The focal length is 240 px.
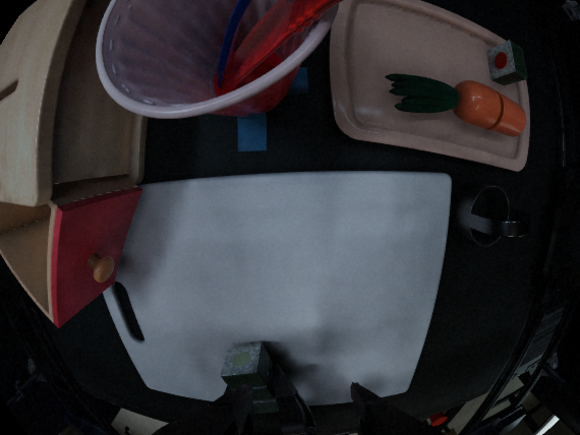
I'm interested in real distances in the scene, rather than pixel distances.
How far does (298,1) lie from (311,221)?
147mm

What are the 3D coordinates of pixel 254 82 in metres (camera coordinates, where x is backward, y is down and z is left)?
(-0.063, -0.039, 0.011)

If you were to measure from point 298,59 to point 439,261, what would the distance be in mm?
206

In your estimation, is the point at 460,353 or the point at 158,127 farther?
the point at 460,353

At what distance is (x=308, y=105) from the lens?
173 millimetres

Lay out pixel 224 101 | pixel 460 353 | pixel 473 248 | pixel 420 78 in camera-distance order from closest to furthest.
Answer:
pixel 224 101
pixel 420 78
pixel 473 248
pixel 460 353

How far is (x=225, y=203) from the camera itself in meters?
0.182

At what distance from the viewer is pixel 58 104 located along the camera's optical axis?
83 millimetres

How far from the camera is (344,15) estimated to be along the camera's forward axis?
14.1 cm

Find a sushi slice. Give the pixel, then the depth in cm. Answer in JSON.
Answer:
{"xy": [233, 373], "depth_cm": 17.2}

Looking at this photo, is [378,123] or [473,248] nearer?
[378,123]

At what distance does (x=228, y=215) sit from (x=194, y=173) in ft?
0.153

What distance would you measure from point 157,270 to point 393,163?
0.749 ft

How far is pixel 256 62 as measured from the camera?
0.313 ft

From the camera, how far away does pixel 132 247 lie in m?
0.193

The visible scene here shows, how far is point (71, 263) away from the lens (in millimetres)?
116

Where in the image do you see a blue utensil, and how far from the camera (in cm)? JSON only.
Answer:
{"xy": [232, 28], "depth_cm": 8.4}

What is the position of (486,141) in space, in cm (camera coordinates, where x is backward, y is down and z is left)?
(-16.8, -7.4, -18.8)

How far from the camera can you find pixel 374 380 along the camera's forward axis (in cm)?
22.3
